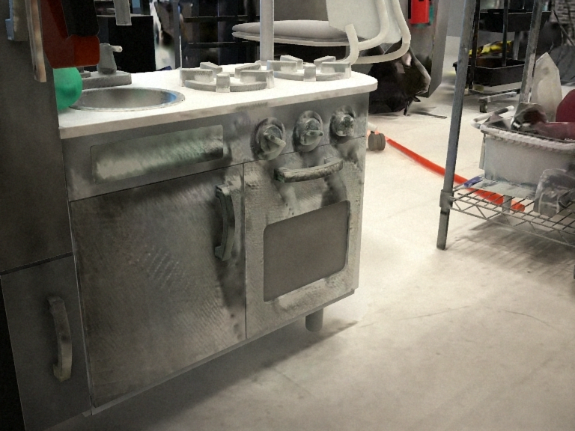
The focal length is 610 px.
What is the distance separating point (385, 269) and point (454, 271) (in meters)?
0.152

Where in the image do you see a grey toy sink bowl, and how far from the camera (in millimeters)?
(96, 102), 843 millimeters

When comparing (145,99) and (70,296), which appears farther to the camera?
(145,99)

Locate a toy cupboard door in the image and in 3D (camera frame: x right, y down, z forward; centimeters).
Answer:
(133, 303), at (-19.3, 11.1, 77.1)

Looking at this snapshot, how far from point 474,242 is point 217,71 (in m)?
0.857

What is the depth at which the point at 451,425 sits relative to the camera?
88.5cm

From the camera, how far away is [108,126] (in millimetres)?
674

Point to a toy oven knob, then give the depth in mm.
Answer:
(347, 122), 929 mm

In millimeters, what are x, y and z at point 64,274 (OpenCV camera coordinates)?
(-252, 67, 694)

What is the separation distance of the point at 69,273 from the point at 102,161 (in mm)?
133

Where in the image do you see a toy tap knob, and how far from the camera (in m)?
[105,61], 0.882 m

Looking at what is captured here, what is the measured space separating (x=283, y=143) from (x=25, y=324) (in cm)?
39.6

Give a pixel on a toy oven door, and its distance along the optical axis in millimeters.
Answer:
(317, 194), 951 millimeters

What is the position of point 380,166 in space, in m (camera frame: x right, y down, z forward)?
(0.320, -0.169, 2.108)

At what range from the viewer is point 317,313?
1093mm

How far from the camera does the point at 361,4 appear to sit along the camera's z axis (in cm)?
200.2

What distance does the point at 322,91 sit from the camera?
2.905 ft

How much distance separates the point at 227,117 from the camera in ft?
2.604

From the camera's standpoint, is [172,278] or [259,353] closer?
[172,278]

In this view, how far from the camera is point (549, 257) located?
1439mm

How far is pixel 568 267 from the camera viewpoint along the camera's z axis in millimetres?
1388

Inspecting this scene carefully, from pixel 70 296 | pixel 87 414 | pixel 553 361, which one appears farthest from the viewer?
pixel 553 361
